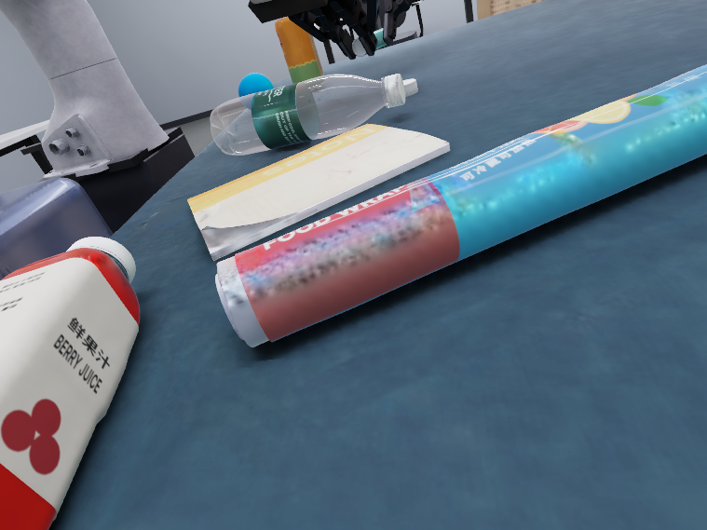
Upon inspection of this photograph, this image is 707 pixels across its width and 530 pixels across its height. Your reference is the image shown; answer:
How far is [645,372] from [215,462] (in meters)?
0.15

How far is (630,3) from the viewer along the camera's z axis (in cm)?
66.5

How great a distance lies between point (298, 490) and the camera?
13.8 centimetres

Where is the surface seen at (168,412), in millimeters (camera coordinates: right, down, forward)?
(-81, 65, 185)

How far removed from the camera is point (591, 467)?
120 mm

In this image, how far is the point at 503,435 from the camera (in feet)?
0.44

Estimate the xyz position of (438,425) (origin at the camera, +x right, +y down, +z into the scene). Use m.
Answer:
(0.029, 0.055, 0.144)

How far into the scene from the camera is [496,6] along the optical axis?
1092 mm

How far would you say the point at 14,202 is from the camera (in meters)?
0.53

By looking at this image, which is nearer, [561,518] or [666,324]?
[561,518]

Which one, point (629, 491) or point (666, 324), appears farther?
point (666, 324)

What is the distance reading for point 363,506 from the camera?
0.13 meters

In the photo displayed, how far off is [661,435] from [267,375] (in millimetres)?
143

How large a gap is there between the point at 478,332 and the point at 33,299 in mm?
189

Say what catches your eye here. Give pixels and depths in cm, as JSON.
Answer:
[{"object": "clear water bottle", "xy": [340, 102], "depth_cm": 44.8}, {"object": "notebook", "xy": [318, 184], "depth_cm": 34.7}]

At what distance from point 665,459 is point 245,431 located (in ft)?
0.45

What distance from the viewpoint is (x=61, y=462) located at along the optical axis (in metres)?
0.16
